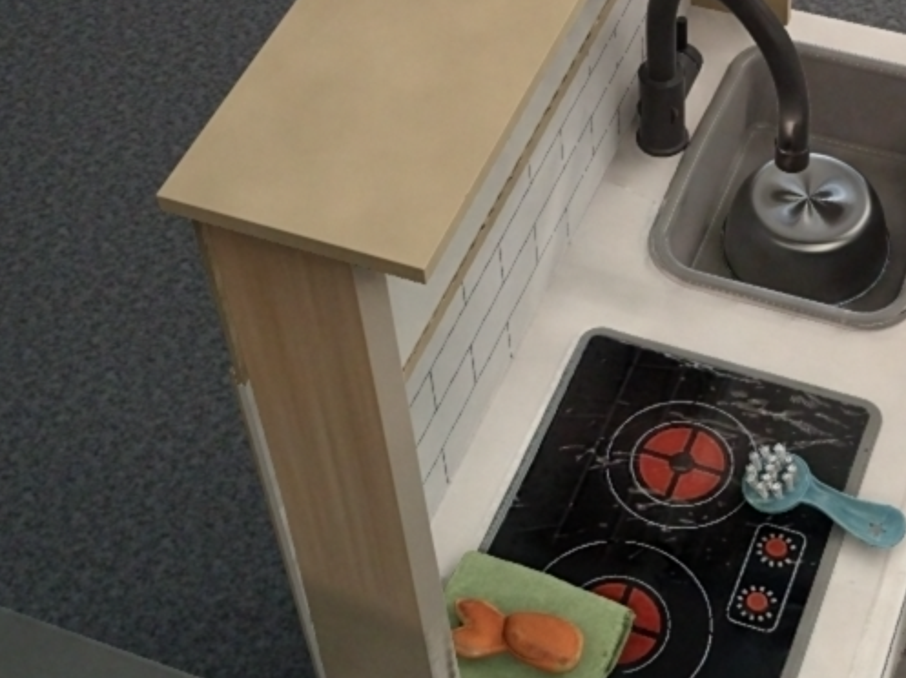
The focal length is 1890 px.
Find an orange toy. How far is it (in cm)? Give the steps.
Pixel: (544, 647)
Edges: (463, 626), (583, 648)
Size in pixels = sqrt((583 - 463)^2 + (648 - 626)^2) = 122 px
Physical size ≈ 6.8 cm
Depth = focal length * physical size / size in pixels = 1890 * 6.8 / 122 = 105.3 cm
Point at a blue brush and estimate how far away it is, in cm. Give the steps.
Pixel: (773, 480)
Edges: (749, 464), (892, 546)
Size in pixels = sqrt((892 - 749)^2 + (546 - 464)^2) = 165 px
Physical size ≈ 9.3 cm
Depth = focal length * physical size / size in pixels = 1890 * 9.3 / 165 = 106.5 cm
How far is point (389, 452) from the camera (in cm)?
81.5
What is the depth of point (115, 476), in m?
1.918
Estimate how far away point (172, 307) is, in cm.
207.1
